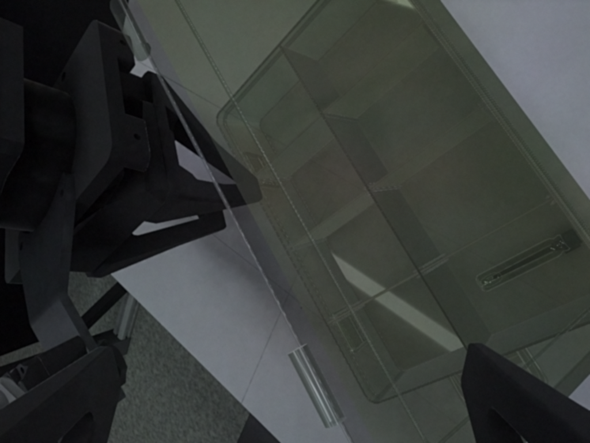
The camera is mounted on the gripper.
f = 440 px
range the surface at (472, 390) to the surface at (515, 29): 18 cm
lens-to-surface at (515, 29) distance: 21 cm
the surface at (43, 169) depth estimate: 15 cm
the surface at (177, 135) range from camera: 21 cm
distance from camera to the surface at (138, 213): 17 cm
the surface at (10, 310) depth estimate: 133 cm
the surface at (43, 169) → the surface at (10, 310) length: 144 cm
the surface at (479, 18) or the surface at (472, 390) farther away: the surface at (479, 18)
